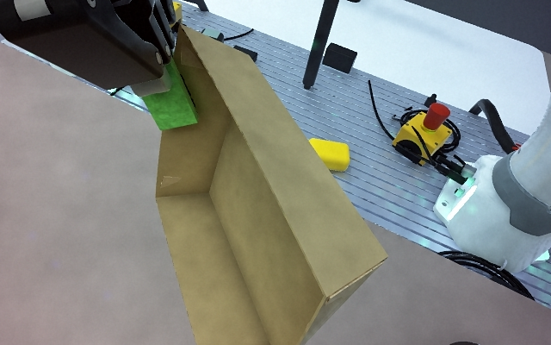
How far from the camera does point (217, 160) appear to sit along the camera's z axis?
0.233 m

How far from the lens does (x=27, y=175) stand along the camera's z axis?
37.3 centimetres

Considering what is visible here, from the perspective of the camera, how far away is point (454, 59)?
106.0 cm

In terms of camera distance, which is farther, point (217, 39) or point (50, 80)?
point (217, 39)

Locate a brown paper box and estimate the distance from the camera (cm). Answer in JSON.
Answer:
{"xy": [235, 210], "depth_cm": 21.6}

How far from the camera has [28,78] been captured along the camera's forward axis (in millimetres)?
469

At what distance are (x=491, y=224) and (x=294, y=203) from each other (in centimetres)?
51.8

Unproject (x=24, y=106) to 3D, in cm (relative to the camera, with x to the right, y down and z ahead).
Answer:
(-30.6, -8.0, 43.5)

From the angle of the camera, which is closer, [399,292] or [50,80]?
[399,292]

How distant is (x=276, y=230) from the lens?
17.5 centimetres

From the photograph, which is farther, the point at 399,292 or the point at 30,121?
the point at 30,121

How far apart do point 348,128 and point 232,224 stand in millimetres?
535

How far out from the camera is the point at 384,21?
45.51 inches

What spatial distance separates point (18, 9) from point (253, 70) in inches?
3.71

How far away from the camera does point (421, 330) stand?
0.336 metres

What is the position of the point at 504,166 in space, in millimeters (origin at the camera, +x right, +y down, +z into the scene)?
(319, -8, 496)

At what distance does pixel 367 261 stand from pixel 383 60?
38.42 inches

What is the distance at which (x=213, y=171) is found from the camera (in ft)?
0.784
